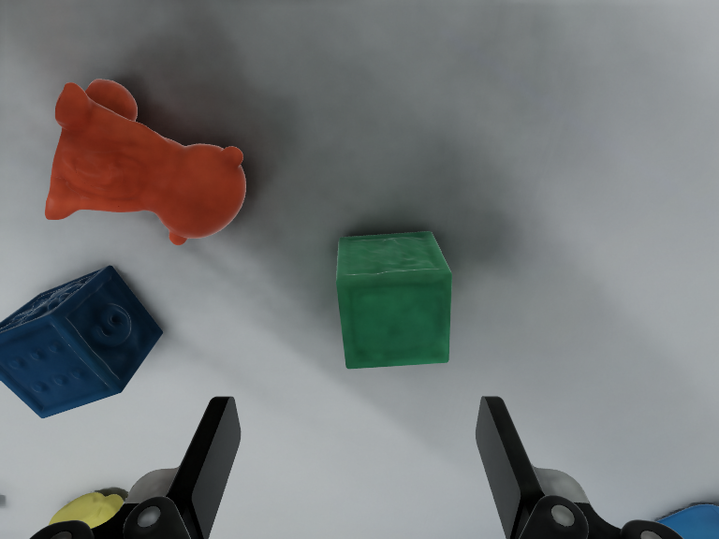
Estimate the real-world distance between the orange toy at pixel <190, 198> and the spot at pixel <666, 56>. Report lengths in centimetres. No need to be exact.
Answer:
Somewhere around 24 centimetres.
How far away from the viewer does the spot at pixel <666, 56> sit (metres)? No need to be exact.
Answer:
Looks like 0.19 metres.
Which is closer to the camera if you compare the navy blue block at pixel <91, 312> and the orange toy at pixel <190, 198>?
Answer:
The orange toy is closer.
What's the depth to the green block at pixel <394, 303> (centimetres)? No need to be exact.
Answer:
About 19 centimetres.
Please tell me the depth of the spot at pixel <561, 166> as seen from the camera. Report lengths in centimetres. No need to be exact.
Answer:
The depth is 22 centimetres.
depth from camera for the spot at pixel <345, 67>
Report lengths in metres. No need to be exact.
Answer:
The depth is 0.19 metres.
